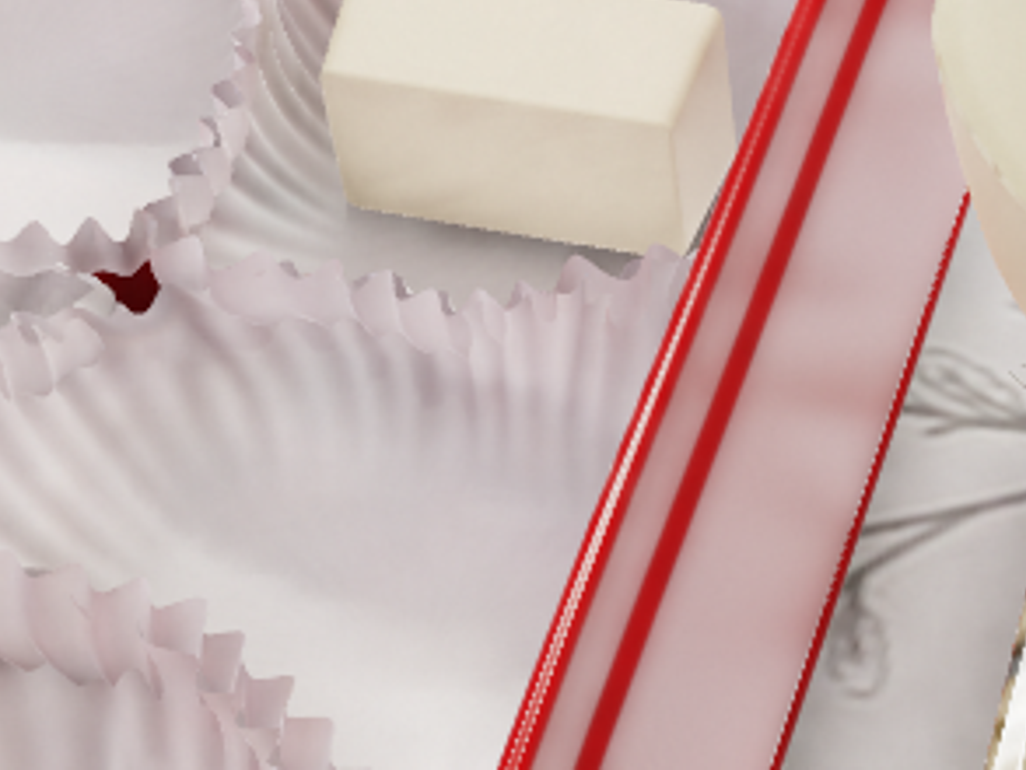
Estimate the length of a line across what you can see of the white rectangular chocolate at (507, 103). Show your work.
Real size ≈ 3.8 cm
Opposite edges: (322, 75), (734, 138)
Size in the image = √((734 − 322)² + (138 − 75)²) = 417 px
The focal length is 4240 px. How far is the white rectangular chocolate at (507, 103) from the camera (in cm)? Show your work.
Distance from the camera = focal length × real size ÷ size in the image = 4240 × 3.8 ÷ 417 = 38.6 cm
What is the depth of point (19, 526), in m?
0.351
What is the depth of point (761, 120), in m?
0.318
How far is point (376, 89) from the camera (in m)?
0.376
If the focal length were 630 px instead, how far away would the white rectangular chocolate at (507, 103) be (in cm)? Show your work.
Distance from the camera = focal length × real size ÷ size in the image = 630 × 3.8 ÷ 417 = 5.7 cm
